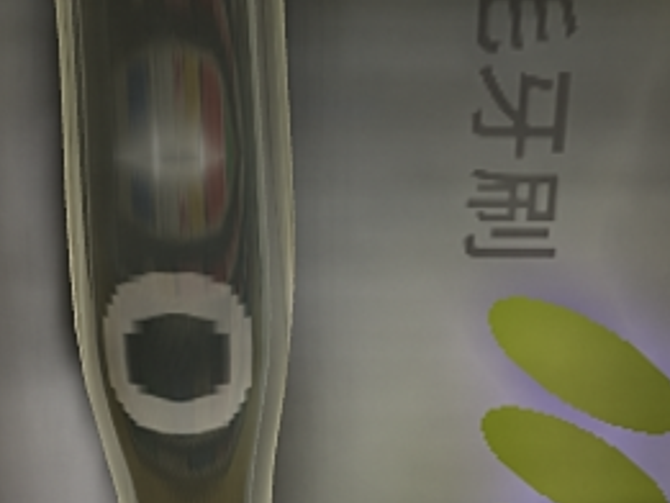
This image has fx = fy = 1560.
**Question:** What is the distance between the camera and the point at [483, 419]?
A) 10.8 centimetres
B) 5.9 centimetres
**Answer:** A) 10.8 centimetres

**Question:** What is the direct line distance between the point at [483, 419] and the point at [365, 173]?
A) 3.7 centimetres
B) 2.1 centimetres
**Answer:** B) 2.1 centimetres

**Question:** How far away does the point at [283, 452] sit from the point where this was shot?
A) 30.6 centimetres
B) 11.0 centimetres
C) 18.3 centimetres
D) 6.6 centimetres
**Answer:** B) 11.0 centimetres

**Question:** Distance of the point at [437, 229] from the lens?
A) 10.0 centimetres
B) 5.6 centimetres
**Answer:** A) 10.0 centimetres

**Question:** how far is the point at [283, 452] from the point at [409, 401] in real life
**Answer:** 1.0 centimetres

**Question:** Give an estimate of the distance between the point at [324, 224] and the point at [458, 273].
**Answer:** 0.9 centimetres

